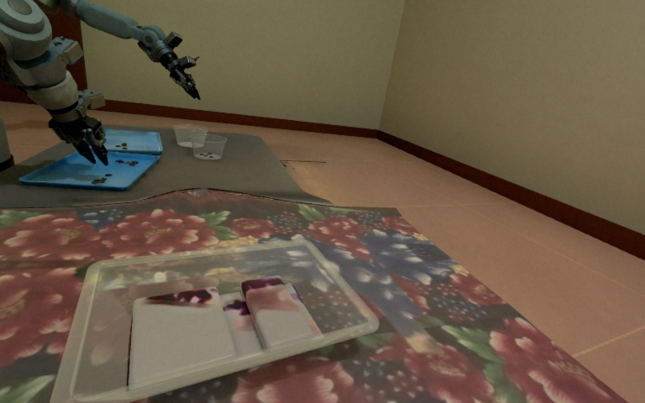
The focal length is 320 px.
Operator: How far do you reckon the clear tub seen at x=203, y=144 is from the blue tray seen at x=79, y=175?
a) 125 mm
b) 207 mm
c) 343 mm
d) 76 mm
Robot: c
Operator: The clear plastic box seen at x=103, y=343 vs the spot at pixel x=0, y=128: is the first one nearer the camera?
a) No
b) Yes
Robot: b
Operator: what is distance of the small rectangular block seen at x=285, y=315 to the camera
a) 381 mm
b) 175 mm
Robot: a
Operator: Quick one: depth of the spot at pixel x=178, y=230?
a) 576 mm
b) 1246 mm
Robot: a
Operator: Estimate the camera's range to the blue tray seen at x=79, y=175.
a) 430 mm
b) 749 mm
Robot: b
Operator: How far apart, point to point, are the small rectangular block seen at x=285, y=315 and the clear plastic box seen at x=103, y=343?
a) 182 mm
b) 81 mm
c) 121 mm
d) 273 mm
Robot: a
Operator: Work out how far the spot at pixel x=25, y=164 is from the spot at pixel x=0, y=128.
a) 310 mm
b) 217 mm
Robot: a
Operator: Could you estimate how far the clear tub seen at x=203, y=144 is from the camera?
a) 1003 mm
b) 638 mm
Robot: a
